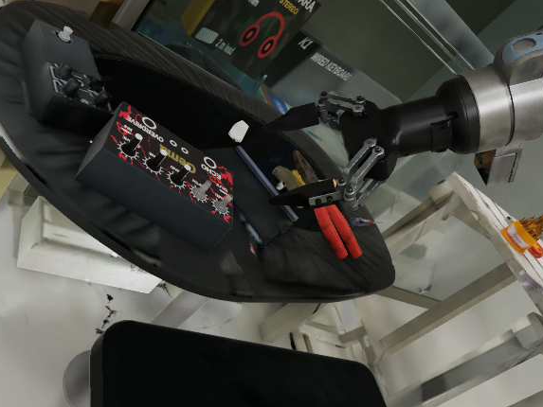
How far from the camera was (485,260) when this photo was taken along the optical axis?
6.146 feet

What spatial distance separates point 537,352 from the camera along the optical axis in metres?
0.77

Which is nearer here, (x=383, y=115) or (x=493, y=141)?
(x=493, y=141)

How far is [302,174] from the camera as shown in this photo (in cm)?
73.7

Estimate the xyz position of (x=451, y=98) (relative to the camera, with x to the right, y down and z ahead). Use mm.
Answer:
(155, -90, 414)

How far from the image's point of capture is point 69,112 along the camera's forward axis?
0.43m

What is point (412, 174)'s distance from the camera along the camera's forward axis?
51.51 inches

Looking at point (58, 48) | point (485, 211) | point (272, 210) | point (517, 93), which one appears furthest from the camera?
point (485, 211)

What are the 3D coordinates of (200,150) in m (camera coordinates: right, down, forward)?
(-0.089, -0.067, 0.587)

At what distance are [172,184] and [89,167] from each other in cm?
7.4

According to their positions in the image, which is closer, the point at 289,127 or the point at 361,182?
the point at 361,182

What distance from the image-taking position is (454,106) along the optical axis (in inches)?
16.19

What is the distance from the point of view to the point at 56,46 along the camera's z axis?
464mm

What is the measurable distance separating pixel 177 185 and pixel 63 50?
0.613ft

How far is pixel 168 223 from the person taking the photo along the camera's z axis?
44.8cm

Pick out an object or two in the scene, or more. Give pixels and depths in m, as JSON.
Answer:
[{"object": "red-handled pliers", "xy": [341, 221], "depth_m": 0.723}]

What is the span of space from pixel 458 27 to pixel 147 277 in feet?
2.64

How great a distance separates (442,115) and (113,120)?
297 millimetres
